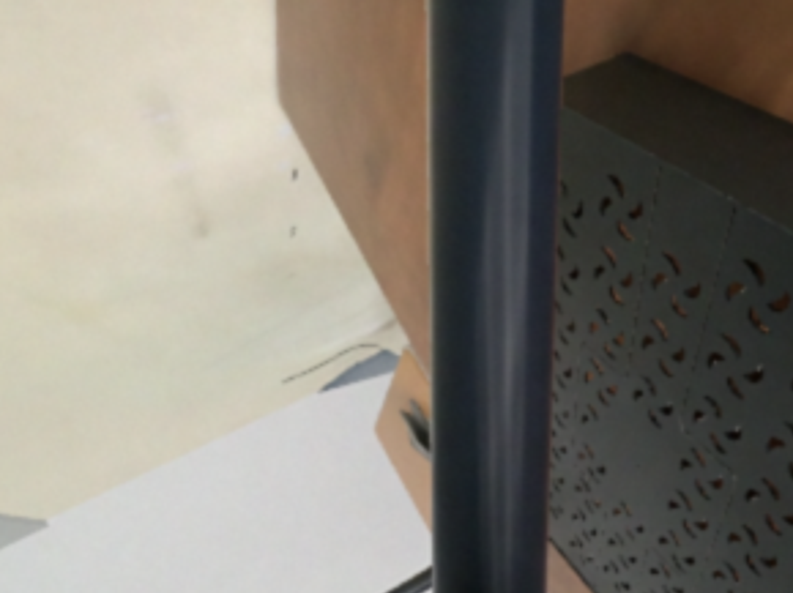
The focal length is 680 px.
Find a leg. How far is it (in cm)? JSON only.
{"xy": [509, 31], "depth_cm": 7.2}
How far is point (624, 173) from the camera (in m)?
0.302
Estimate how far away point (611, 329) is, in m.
0.366
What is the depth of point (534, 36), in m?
0.073
